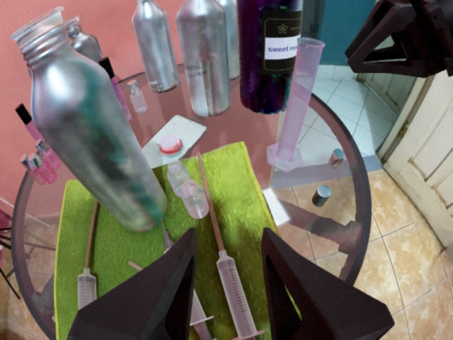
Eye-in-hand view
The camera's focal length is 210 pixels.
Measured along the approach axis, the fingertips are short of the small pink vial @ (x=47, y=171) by 144 mm.
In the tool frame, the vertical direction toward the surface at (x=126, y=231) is down.
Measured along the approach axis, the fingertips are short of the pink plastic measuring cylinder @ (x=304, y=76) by 96 mm.
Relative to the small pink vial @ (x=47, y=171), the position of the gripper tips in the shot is lower.
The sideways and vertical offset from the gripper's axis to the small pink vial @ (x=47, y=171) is 288 mm to the left and 31 mm down.
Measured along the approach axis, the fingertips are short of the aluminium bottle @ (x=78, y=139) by 22 mm.
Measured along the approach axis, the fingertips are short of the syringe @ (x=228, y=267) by 37 mm.
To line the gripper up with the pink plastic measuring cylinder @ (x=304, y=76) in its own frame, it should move 66 mm to the right and 83 mm up.
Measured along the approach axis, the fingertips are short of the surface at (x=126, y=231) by 83 mm.
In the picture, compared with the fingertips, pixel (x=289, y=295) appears lower.
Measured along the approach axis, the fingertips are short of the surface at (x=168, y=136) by 199 mm.
